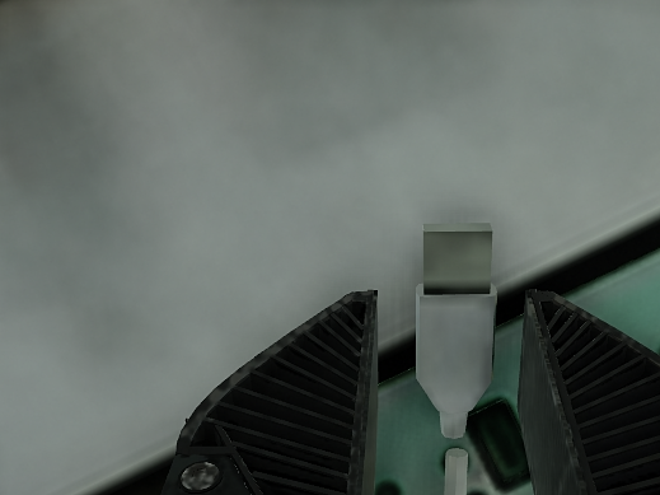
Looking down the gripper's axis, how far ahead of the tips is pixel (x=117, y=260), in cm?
About 1.9 cm, forward only.
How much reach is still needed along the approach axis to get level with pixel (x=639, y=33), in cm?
3.9 cm from the fingertips.
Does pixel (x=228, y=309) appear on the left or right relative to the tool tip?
Easy: left.
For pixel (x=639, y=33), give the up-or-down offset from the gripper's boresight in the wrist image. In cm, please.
Target offset 4.7 cm up.
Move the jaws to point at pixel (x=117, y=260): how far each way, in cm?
About 6.6 cm left and 0.8 cm up.
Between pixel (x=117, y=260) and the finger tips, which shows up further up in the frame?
In the frame, pixel (x=117, y=260) appears further up.
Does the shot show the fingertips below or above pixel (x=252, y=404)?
In the shot, the fingertips are above pixel (x=252, y=404).
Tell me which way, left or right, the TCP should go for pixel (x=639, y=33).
Confirmed: right.
